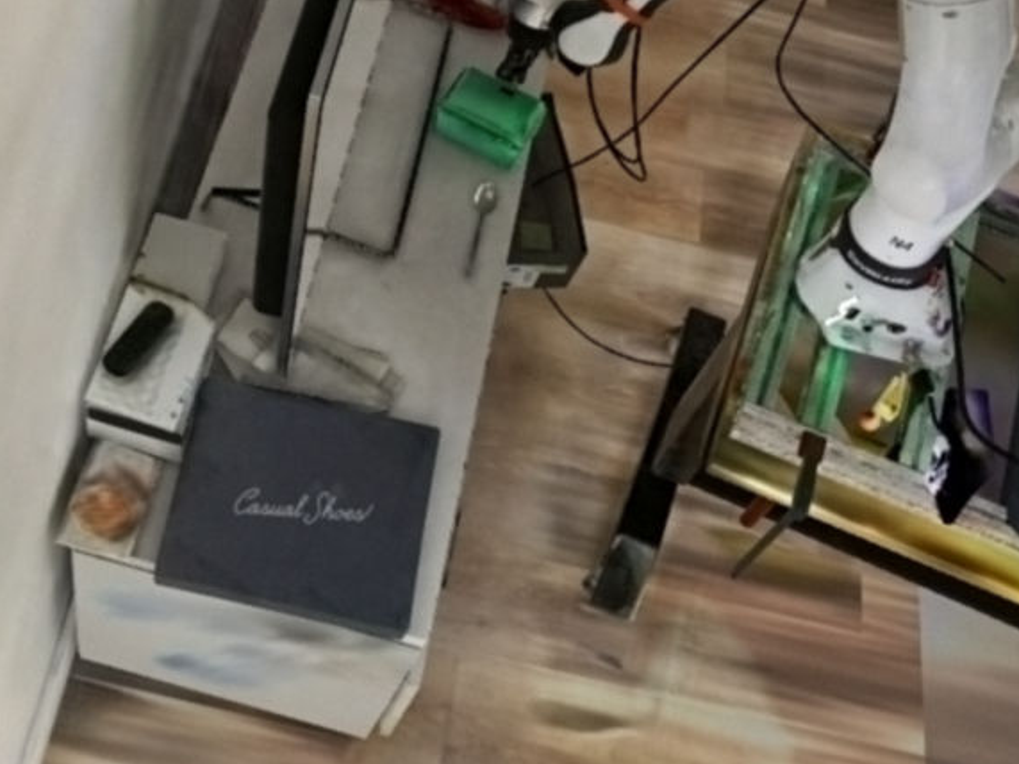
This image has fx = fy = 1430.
1. Find the true width of the dark grey flat box @ (265, 461). Give it in m.
Approximately 0.31 m.
2. How far away does the dark grey flat box @ (265, 461) sit from the point where this was shot? Give it in m.
The camera is 1.77 m from the dark grey flat box @ (265, 461).
